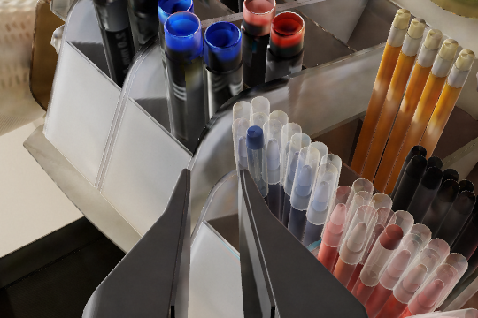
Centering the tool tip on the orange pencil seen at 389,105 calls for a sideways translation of 8.7 cm right.
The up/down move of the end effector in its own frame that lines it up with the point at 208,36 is 3.1 cm up.
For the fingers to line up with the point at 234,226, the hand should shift 1.3 cm right.
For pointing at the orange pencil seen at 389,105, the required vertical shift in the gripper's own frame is down.
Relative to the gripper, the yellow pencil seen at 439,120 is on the right.
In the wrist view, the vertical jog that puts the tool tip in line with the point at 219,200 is 4.4 cm down.
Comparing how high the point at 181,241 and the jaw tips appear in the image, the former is lower.
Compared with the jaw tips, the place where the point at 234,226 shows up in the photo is lower.
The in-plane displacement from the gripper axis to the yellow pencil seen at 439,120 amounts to 10.3 cm right and 1.4 cm down.
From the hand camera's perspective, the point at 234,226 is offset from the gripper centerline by 7.3 cm down.
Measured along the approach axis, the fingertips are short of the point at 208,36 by 6.5 cm.
